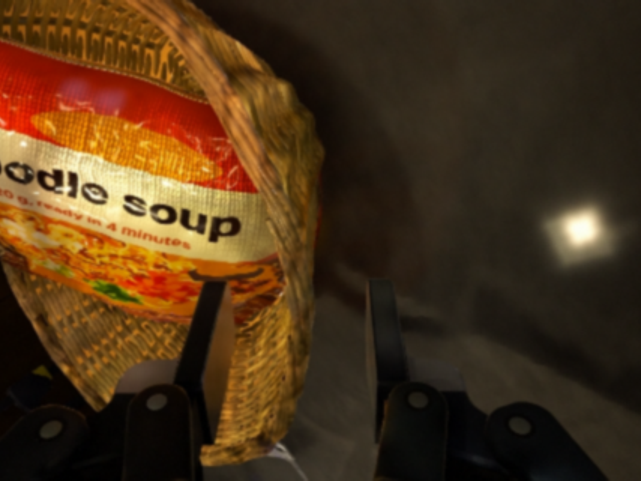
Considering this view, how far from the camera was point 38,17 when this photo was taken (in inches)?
8.08

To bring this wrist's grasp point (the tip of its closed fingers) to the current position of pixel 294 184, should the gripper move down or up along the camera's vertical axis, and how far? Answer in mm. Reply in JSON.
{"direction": "up", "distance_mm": 35}

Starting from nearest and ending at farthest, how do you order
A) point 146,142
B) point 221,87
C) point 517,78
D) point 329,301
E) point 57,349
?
1. point 221,87
2. point 517,78
3. point 146,142
4. point 329,301
5. point 57,349

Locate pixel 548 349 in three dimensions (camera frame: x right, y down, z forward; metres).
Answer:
(0.080, 0.038, 0.195)

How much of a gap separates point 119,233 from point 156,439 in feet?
0.392

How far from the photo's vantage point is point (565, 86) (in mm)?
153

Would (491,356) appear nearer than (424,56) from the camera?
No

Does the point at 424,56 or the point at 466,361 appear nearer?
the point at 424,56

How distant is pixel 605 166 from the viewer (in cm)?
15.7

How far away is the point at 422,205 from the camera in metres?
0.198

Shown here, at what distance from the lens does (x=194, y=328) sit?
13.1 cm

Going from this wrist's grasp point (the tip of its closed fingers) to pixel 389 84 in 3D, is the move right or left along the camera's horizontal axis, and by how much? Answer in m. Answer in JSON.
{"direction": "right", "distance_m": 0.029}

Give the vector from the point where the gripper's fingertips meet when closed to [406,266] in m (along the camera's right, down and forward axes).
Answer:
(0.039, -0.008, 0.060)

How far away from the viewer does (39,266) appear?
23.9 centimetres

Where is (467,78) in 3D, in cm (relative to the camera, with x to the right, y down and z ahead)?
(4.4, -4.9, 16.8)

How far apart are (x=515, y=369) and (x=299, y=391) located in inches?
3.24

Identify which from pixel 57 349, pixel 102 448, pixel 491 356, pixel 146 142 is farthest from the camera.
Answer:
pixel 57 349

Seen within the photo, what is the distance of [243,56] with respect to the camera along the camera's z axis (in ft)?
0.548

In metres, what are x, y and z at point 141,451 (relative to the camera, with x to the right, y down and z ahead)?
(-0.032, 0.038, 0.100)

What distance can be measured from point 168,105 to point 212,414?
10.8 centimetres

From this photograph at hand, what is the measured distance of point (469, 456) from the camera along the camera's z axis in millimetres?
105

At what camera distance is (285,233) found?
150 mm

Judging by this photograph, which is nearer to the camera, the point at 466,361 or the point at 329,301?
the point at 466,361

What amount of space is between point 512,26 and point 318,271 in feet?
0.417

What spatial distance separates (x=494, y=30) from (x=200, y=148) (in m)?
0.100

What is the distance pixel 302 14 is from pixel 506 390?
0.516 ft

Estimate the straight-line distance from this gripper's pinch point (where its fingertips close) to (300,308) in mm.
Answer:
9
